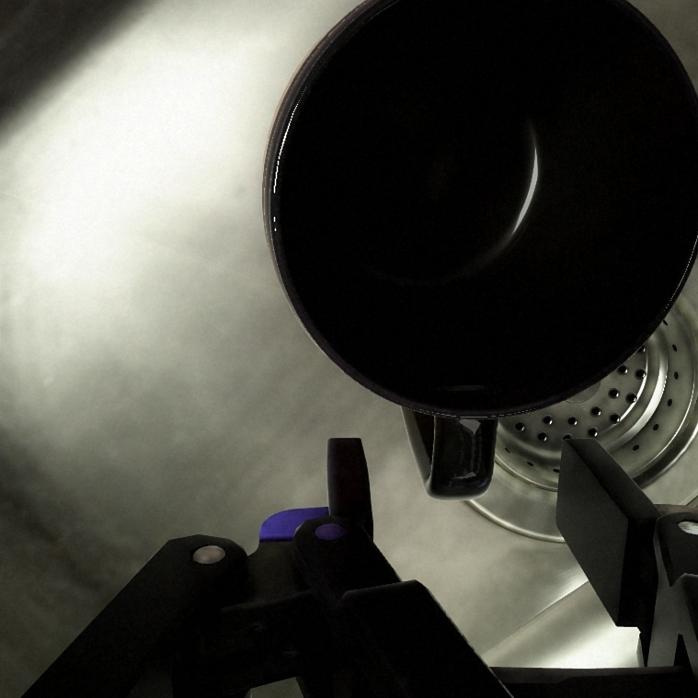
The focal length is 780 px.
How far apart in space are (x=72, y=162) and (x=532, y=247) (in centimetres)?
14.7

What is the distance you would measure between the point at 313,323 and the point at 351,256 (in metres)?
0.101

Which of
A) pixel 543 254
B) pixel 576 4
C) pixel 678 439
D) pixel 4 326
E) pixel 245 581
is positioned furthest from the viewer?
pixel 678 439

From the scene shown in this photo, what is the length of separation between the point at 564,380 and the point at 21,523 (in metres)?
0.192

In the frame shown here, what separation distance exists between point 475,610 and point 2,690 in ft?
0.530

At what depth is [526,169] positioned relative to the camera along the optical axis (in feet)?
0.807

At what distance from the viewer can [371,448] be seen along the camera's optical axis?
0.900ft

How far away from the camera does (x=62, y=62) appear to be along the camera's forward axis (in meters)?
0.236

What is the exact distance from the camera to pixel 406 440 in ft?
0.901

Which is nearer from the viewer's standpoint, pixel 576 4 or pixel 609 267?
pixel 576 4

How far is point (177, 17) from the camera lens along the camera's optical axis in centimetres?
23.5

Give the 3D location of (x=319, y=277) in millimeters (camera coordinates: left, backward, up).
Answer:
(8, -225, 21)

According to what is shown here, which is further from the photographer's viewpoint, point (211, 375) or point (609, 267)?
point (211, 375)

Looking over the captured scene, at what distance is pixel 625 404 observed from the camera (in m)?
0.302

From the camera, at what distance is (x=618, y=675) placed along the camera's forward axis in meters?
0.095

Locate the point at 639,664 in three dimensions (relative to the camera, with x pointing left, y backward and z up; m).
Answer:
(-0.048, -0.129, -0.053)

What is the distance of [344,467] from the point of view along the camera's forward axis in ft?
0.490

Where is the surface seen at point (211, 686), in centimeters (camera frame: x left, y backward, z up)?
(2.0, -11.4, -5.0)

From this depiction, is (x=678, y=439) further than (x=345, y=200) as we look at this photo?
Yes

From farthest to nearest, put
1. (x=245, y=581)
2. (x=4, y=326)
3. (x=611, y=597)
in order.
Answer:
(x=4, y=326)
(x=611, y=597)
(x=245, y=581)

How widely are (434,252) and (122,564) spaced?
15.4 cm

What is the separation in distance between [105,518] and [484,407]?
166 millimetres

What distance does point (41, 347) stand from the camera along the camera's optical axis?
0.851 feet
